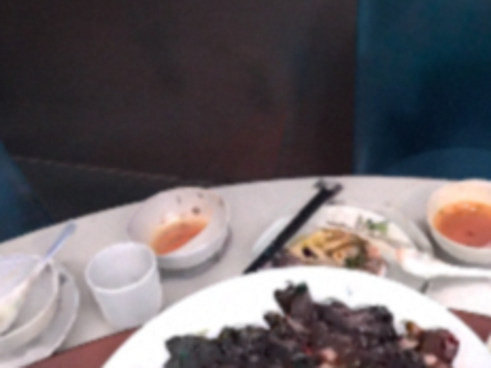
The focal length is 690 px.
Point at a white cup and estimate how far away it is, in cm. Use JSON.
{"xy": [120, 273], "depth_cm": 76.7}
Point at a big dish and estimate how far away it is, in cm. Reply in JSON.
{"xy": [245, 290], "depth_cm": 65.7}
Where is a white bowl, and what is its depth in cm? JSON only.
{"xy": [475, 222], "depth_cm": 81.8}
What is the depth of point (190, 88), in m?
1.90
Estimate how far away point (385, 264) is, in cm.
77.6
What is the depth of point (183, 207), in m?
0.86
